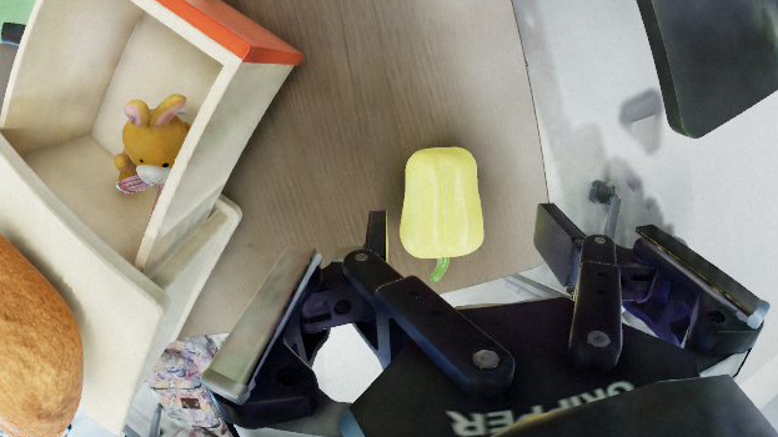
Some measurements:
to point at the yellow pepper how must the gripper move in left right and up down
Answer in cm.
You'd go 1.0 centimeters left and 0.3 centimeters up.
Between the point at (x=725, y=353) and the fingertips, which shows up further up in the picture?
In the picture, the fingertips appear further up.
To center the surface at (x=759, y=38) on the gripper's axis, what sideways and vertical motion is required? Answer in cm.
You'd move 24.8 centimeters right and 10.9 centimeters up.
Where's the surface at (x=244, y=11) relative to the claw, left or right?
My answer: left.
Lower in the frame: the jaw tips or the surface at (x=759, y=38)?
In the frame, the jaw tips appear lower than the surface at (x=759, y=38).
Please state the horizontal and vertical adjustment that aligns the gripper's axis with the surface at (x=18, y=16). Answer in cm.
Go 33.0 centimeters left and 13.6 centimeters up.
